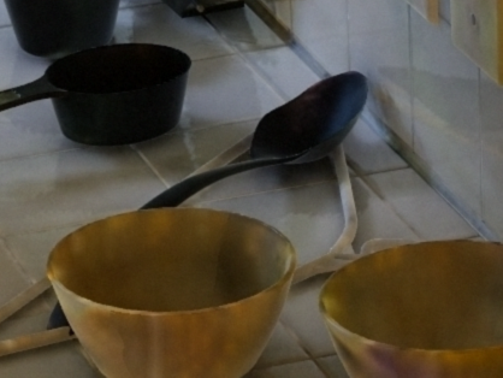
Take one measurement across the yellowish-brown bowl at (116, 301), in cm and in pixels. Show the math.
Real size ≈ 12.3 cm
Edges: (55, 292), (288, 292)
Apparent size = 288 - 55 = 233 px
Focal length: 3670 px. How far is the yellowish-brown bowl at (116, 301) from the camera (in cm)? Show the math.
Depth = focal length * real size / apparent size = 3670 * 12.3 / 233 = 193.7 cm
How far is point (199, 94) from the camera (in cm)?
234.2
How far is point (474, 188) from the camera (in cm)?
211.7
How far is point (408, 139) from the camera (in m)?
2.22
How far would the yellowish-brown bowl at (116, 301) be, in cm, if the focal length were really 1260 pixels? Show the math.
Depth = focal length * real size / apparent size = 1260 * 12.3 / 233 = 66.5 cm
